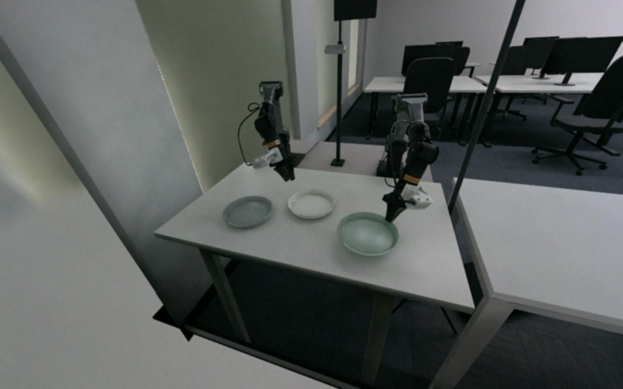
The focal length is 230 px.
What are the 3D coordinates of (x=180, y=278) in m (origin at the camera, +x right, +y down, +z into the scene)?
(-0.664, 0.426, 1.180)

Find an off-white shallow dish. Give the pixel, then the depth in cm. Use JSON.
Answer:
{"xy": [302, 203], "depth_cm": 92.7}

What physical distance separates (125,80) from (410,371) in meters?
1.661

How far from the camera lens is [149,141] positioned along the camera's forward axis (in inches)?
36.65

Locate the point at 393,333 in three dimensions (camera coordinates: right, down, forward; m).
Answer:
(0.422, 0.720, 1.195)

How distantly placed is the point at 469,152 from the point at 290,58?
1.933 m

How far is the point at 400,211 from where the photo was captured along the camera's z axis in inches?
28.50

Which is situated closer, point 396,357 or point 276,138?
point 276,138

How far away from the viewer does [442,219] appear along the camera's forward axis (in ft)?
2.680

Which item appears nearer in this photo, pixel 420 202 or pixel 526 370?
pixel 420 202

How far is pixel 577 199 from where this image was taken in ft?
2.846

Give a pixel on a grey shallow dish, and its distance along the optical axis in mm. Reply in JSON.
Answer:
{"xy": [237, 213], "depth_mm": 895}

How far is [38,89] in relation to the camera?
0.622 m

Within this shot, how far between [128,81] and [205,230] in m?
0.602

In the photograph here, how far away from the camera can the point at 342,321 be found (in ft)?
4.131

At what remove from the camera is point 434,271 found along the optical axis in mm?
634

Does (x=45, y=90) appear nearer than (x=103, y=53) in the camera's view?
Yes

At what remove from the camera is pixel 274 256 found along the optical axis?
2.312 feet

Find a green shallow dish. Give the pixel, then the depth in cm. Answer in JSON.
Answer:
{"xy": [358, 228], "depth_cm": 75.1}

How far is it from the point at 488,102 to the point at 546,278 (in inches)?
19.61
